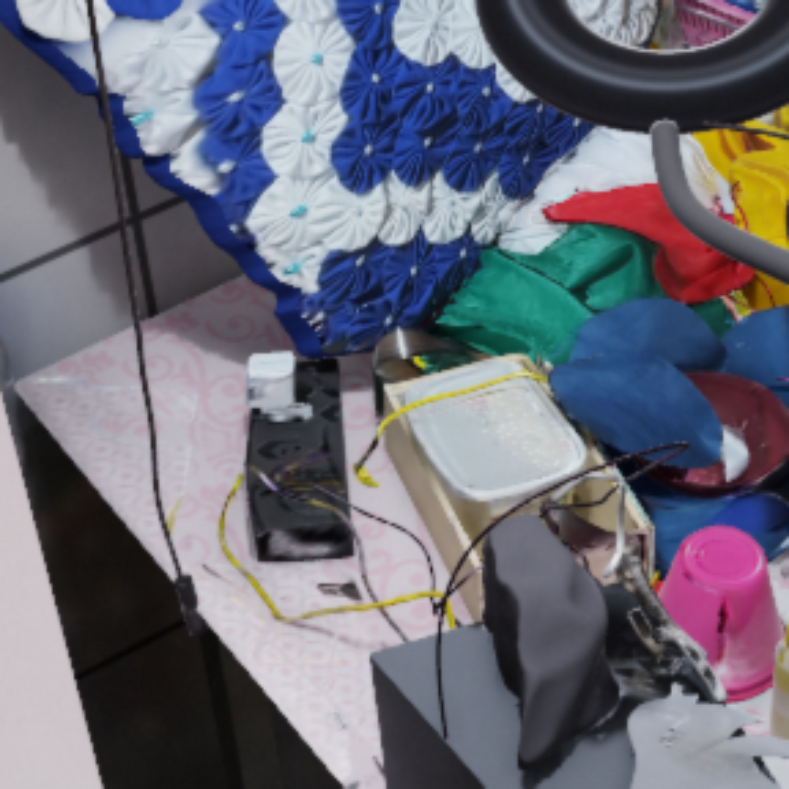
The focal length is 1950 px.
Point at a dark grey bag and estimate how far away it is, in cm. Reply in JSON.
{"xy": [543, 595], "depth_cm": 98.4}
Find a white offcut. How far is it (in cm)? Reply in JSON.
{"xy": [675, 752], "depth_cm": 98.4}
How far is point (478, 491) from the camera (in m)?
1.259
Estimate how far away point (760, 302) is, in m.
1.426
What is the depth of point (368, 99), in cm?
131.0
